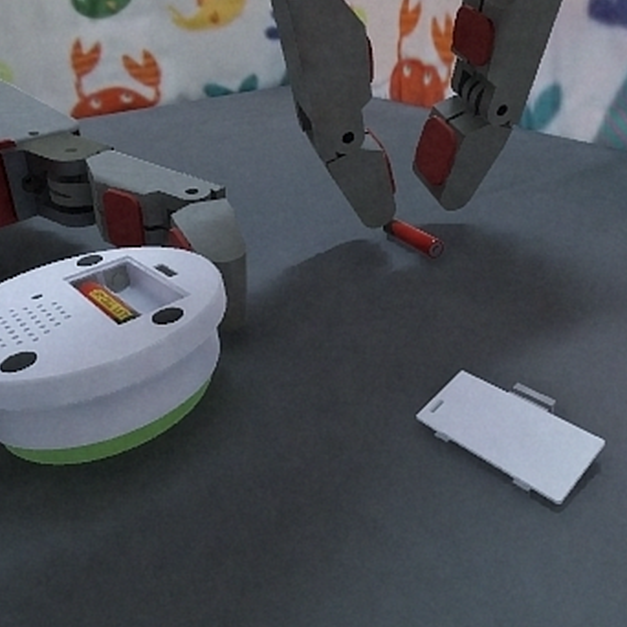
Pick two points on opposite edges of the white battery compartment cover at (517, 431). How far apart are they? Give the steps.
True size ≈ 5.0 cm
Endpoints: (444, 387), (583, 472)
Apparent size = sqrt((583 - 444)^2 + (472 - 387)^2) = 163 px
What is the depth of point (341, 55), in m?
0.234
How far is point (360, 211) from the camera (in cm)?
29.0
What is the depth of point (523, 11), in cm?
25.2
